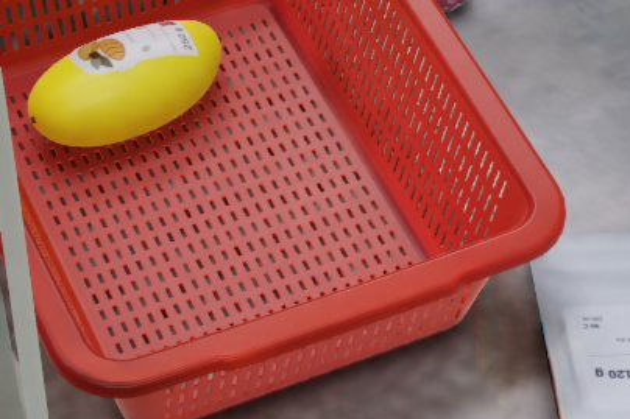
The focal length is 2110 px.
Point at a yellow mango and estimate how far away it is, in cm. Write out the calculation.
Location: (102, 112)
Endpoints: (29, 118), (219, 58)
Span in pixels = √((219 − 29)² + (118 − 58)²) = 199 px
Real span ≈ 11.3 cm
Distance = focal length × real span ÷ span in pixels = 2110 × 11.3 ÷ 199 = 119.8 cm
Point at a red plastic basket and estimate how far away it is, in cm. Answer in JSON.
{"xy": [67, 323], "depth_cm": 99.1}
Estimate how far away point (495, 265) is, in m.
1.026
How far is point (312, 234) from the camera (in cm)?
116.2
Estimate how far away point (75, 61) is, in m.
1.159
